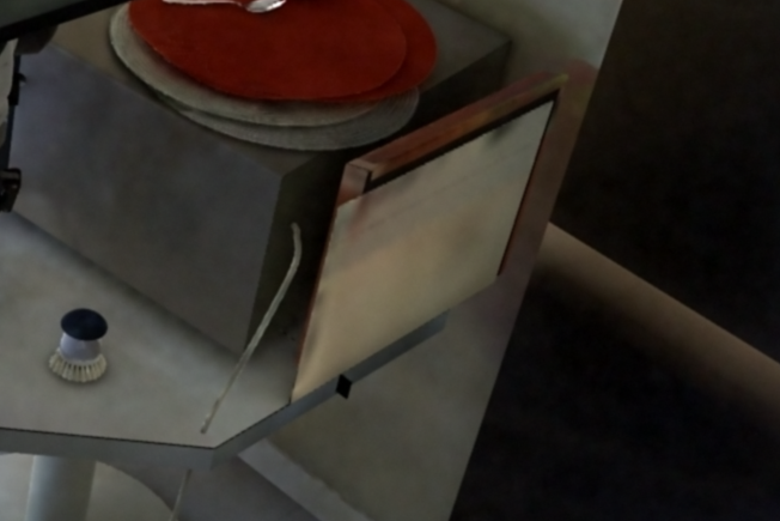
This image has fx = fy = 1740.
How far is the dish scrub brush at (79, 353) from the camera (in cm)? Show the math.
True size ≈ 9.1 cm
Endpoints: (73, 379), (92, 310)
Apparent size = √((92 − 73)² + (379 − 310)²) = 72 px
Depth = focal length × true size / apparent size = 1740 × 9.1 / 72 = 219.9 cm
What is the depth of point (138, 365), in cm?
222.3
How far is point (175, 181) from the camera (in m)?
2.190
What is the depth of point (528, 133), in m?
2.327
